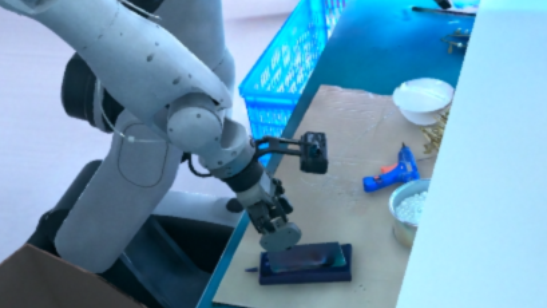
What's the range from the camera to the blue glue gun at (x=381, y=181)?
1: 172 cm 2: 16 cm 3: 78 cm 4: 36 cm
1: 172 cm

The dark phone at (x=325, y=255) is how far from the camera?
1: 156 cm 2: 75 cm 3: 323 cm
1: 156 cm

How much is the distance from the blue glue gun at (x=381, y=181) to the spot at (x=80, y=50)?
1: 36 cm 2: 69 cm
2: 69 cm

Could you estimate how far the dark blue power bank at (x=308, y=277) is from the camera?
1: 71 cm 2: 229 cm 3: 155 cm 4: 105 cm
3: 155 cm

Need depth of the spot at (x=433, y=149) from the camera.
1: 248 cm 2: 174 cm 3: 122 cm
2: 174 cm

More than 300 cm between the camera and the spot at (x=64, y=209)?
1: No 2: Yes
1: No

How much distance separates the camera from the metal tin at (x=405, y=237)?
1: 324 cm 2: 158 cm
2: 158 cm

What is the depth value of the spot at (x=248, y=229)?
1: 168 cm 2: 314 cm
1: 168 cm

